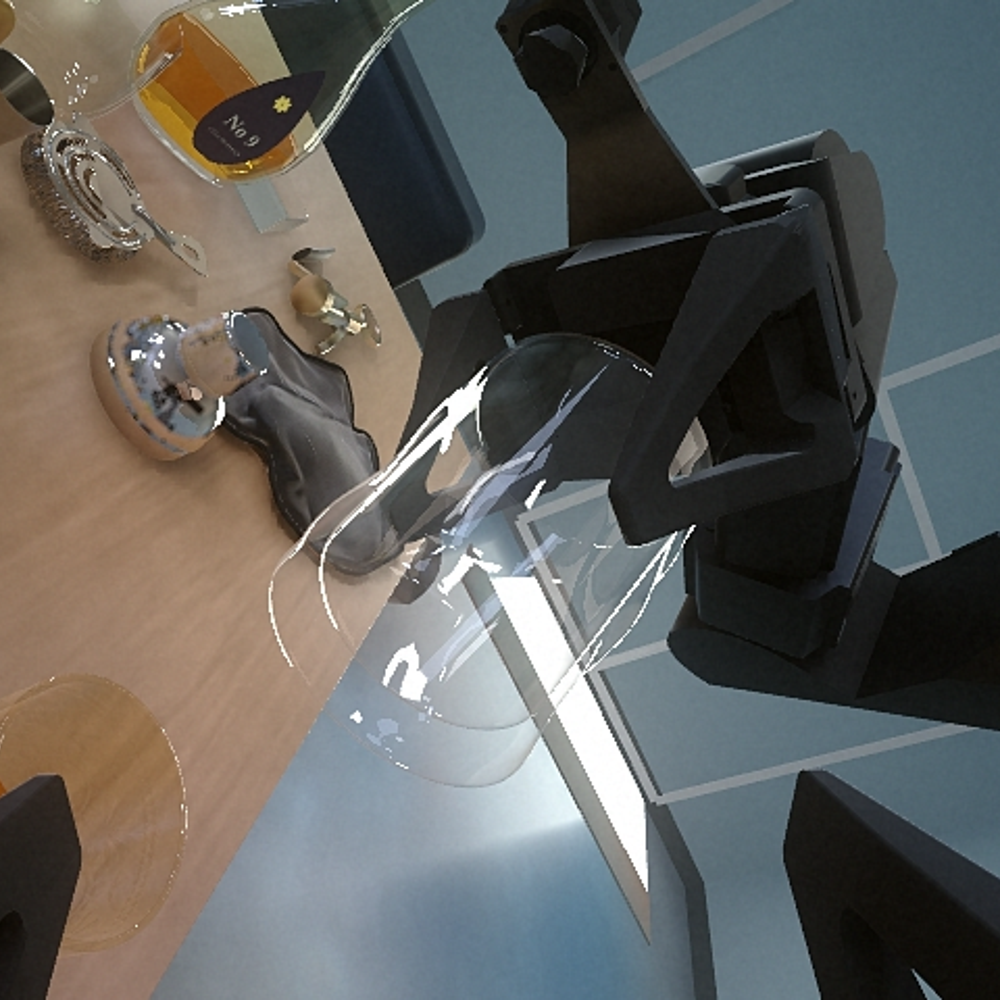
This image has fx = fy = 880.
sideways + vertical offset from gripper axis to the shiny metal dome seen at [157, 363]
Left 15.5 centimeters and down 6.3 centimeters
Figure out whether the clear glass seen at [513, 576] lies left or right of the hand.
Right
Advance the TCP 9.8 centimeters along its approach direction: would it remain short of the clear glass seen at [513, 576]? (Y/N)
N
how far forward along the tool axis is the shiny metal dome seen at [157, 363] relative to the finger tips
39.6 centimeters
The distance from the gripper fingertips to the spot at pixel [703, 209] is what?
19.2 centimeters
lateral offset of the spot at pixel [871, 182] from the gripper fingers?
Right 14.6 centimeters
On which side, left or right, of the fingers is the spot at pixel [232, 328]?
Left
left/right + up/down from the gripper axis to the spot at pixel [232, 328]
Left 11.4 centimeters and down 4.6 centimeters
